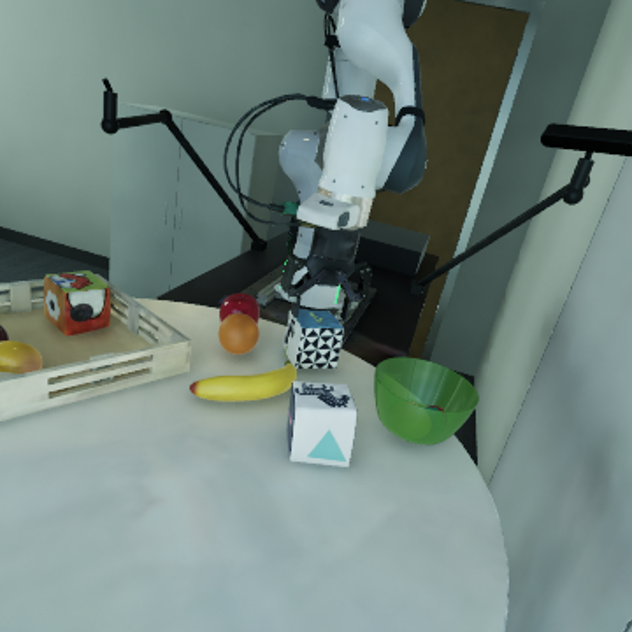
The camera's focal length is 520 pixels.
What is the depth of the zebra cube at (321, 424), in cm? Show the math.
Physical size: about 10.5 cm
Edges: (317, 463), (326, 382)
Size in the image = sqrt((326 - 317)^2 + (463 - 382)^2) = 81 px
Depth = focal length * physical size / size in the image = 520 * 10.5 / 81 = 67.4 cm
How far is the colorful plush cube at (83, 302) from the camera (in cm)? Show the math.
Physical size: about 10.3 cm
Edges: (44, 302), (110, 302)
Size in the image = 110 - 44 = 66 px
Depth = focal length * physical size / size in the image = 520 * 10.3 / 66 = 81.2 cm
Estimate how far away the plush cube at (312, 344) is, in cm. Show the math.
Physical size: about 10.2 cm
Edges: (311, 368), (315, 310)
Size in the image = sqrt((315 - 311)^2 + (368 - 310)^2) = 58 px
Depth = focal length * physical size / size in the image = 520 * 10.2 / 58 = 91.4 cm
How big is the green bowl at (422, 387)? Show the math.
Physical size: about 13.7 cm
Edges: (373, 377), (464, 423)
Size in the image = sqrt((464 - 373)^2 + (423 - 377)^2) = 102 px
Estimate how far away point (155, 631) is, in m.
0.431
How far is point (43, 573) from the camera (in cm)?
45.9
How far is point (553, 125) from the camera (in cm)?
97.0
